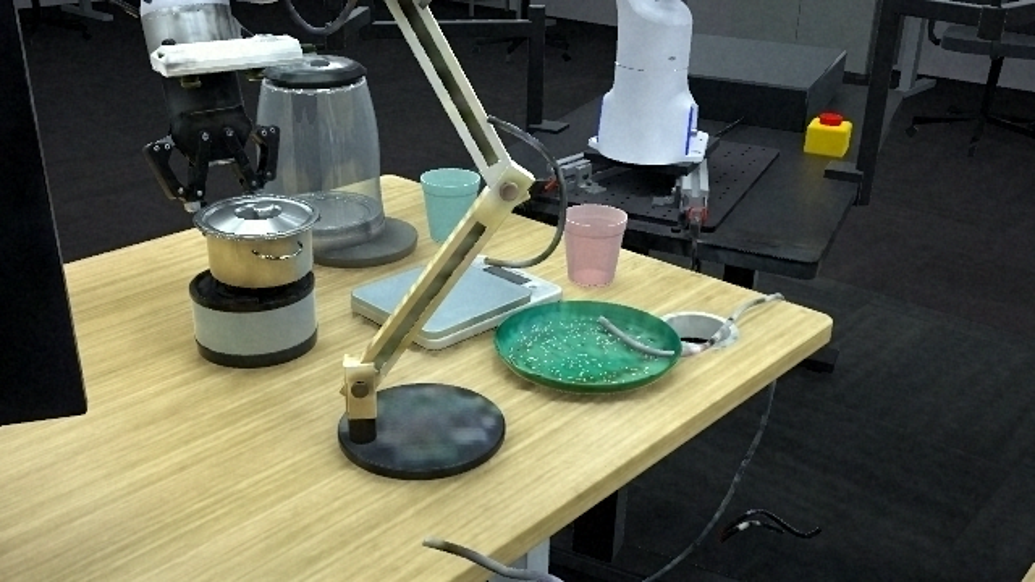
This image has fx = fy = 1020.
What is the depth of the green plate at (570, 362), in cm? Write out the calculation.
Physical span ~ 19.1 cm
Edges: (494, 347), (682, 347)
Span in pixels = 682 - 494 = 188 px
Distance = focal length * physical span / span in pixels = 1020 * 19.1 / 188 = 103.6 cm
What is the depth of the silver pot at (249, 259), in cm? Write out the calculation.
Physical span ~ 10.0 cm
Edges: (207, 250), (312, 249)
Span in pixels = sqrt((312 - 207)**2 + (250 - 249)**2) = 105 px
Distance = focal length * physical span / span in pixels = 1020 * 10.0 / 105 = 97.1 cm
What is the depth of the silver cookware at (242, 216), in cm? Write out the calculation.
Physical span ~ 11.9 cm
Edges: (196, 216), (319, 216)
Span in pixels = 319 - 196 = 123 px
Distance = focal length * physical span / span in pixels = 1020 * 11.9 / 123 = 98.7 cm
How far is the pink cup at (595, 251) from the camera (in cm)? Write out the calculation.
Physical span ~ 10.3 cm
Edges: (595, 205), (595, 287)
Span in pixels = 287 - 205 = 82 px
Distance = focal length * physical span / span in pixels = 1020 * 10.3 / 82 = 128.1 cm
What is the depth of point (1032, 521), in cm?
203.1
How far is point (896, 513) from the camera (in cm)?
204.8
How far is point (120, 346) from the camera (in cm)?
104.8
